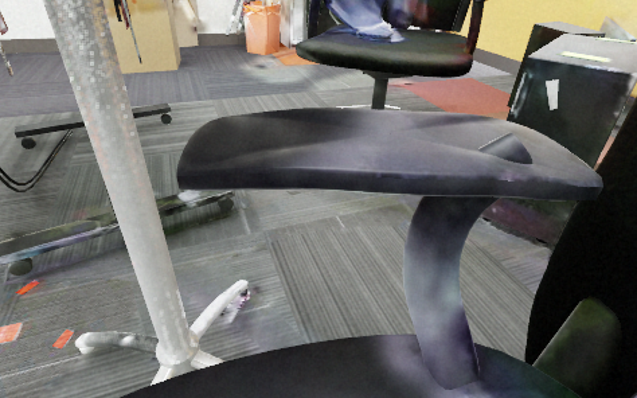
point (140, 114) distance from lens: 163.5 centimeters.
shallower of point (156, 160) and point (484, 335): Point (484, 335).
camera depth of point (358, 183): 17.4 centimeters.
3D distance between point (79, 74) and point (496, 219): 115.1 centimeters.
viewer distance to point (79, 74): 36.1 centimeters.
